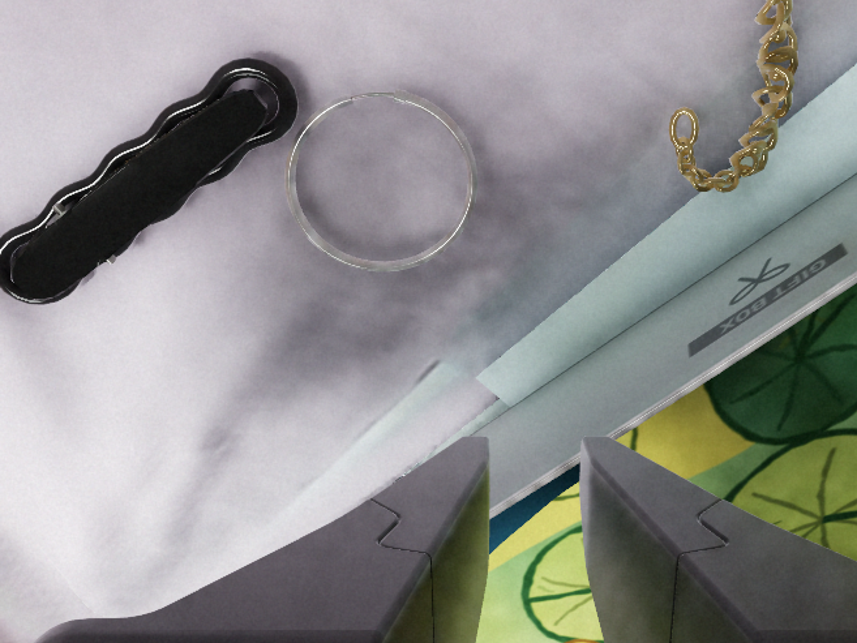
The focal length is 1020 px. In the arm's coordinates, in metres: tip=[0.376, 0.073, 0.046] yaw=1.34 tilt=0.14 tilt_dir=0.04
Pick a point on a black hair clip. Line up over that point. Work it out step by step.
Black hair clip: at (187, 157)
Going straight down, the gripper lands at: (516, 273)
Error right in the image ≈ -0.055 m
Error up in the image ≈ 0.030 m
Image right, in the arm's axes = (cos(yaw), sin(yaw)) = (cos(1.34), sin(1.34)) = (0.229, 0.973)
Image up, in the arm's axes = (-sin(yaw), cos(yaw)) = (-0.973, 0.229)
Move = error right × image right + error up × image up = -0.055 × (0.229, 0.973) + 0.030 × (-0.973, 0.229) = (-0.042, -0.047) m
Target = tip + move = (0.376, 0.073) + (-0.042, -0.047) = (0.334, 0.026) m
Length of the move = √((-0.042)² + (-0.047)²) = 0.063 m
Lined up to begin with (within 0.02 m)? 0.063 ≥ 0.02, so no
